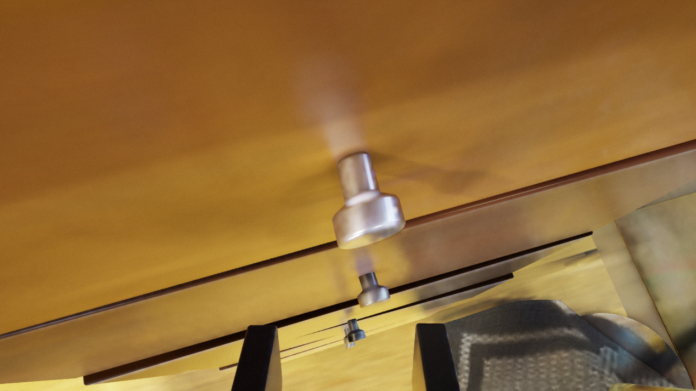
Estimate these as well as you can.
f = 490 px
Of the spot at pixel (488, 37) and the spot at pixel (148, 225), which one is farther from the camera? Tell me briefly.
That would be the spot at pixel (148, 225).
Of the spot at pixel (644, 266) and the spot at pixel (520, 140), which one is farther from the camera? Tell me briefly.
That would be the spot at pixel (644, 266).
How far is the spot at pixel (661, 277) from me, looking through this camera? Tell me briefly.
112.1 cm.
What's the distance to the spot at pixel (152, 390) from the camera position? Tell me briefly.
Approximately 104.4 cm.
Compute the depth of the spot at pixel (604, 247) in camera coordinates. Tell me briefly.
Depth: 114.9 cm.
How far is the spot at pixel (152, 390) away from the spot at pixel (520, 140)? Tell me briefly.
Around 111.7 cm, point to point.
Length of the straight line joining the spot at pixel (604, 247) and the spot at pixel (488, 37)? Tell me briefly.
Best guess: 123.2 cm.
